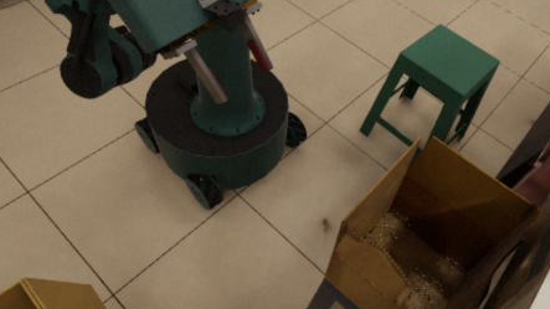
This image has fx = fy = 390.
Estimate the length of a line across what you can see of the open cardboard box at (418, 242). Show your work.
Physical size ≈ 24.4 cm
Edges: (358, 201), (487, 290)
Apparent size = √((487 - 358)² + (290 - 201)²) = 157 px
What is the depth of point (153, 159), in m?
1.485
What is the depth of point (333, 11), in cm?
217.9
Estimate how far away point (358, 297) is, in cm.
75.5
